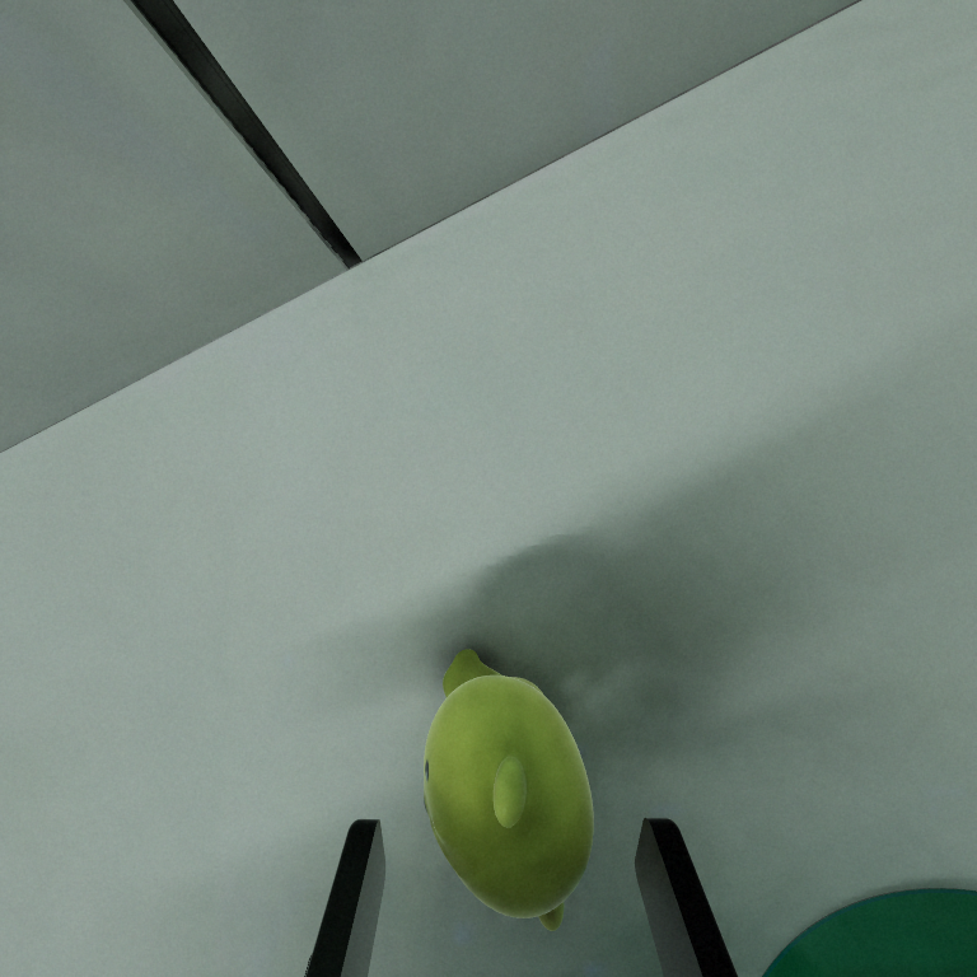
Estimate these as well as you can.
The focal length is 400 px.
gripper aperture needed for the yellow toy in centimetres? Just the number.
4
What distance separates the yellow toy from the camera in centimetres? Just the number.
8
